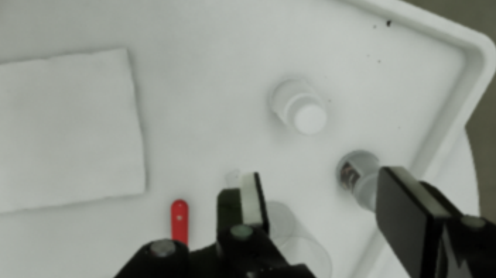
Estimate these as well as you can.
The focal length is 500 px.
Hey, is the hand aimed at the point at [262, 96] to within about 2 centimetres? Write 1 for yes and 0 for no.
0
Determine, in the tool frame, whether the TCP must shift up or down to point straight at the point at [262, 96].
Down.
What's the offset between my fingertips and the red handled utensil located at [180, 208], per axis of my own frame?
Left: 6.5 centimetres, down: 14.7 centimetres, forward: 29.4 centimetres.
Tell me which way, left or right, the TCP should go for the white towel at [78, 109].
Left.
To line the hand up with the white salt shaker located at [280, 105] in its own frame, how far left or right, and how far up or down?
Right: 2.5 centimetres, down: 3.9 centimetres.
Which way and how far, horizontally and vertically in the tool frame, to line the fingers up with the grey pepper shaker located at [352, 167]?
Right: 10.0 centimetres, down: 10.5 centimetres.
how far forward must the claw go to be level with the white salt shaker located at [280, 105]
27.5 centimetres.
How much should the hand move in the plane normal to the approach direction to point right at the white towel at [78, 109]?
Left: 15.5 centimetres, down: 4.7 centimetres.
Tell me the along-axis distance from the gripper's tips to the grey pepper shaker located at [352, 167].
29.8 centimetres.
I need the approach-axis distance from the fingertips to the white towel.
29.0 centimetres.
